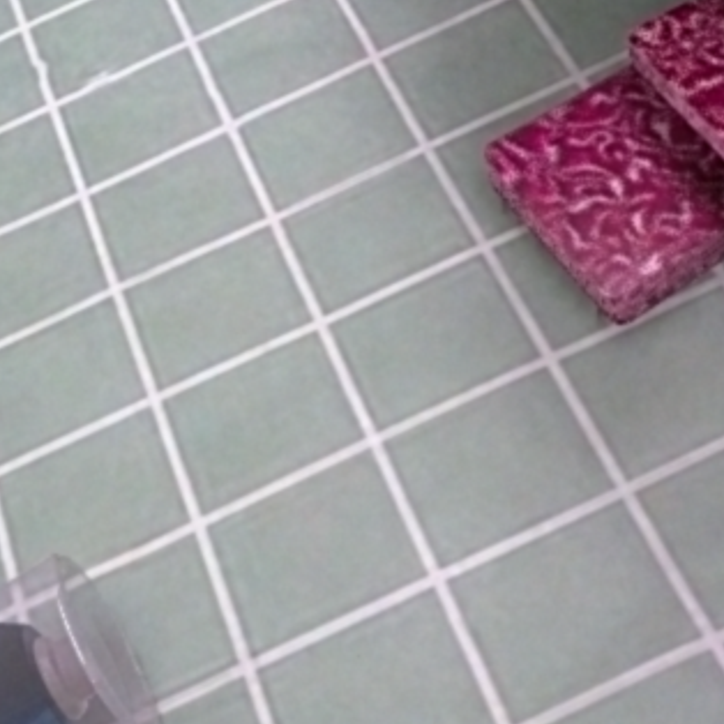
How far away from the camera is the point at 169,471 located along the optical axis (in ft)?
1.196

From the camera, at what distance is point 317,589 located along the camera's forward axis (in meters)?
0.340

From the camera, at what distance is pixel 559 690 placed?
31.7 centimetres

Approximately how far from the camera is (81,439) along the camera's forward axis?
37.4 cm

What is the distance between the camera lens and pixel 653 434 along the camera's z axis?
0.341 meters

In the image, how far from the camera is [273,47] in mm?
428

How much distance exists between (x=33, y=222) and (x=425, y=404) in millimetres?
138

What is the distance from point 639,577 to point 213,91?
19.6cm

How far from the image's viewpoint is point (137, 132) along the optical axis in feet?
1.394

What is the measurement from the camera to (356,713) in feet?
1.065

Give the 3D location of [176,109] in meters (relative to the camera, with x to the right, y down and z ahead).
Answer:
(-0.056, -0.077, 0.425)

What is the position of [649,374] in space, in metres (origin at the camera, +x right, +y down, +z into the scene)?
(0.069, 0.003, 0.348)

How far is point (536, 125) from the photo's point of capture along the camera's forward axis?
1.239 feet

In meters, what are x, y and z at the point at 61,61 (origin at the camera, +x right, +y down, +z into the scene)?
(-0.096, -0.096, 0.446)
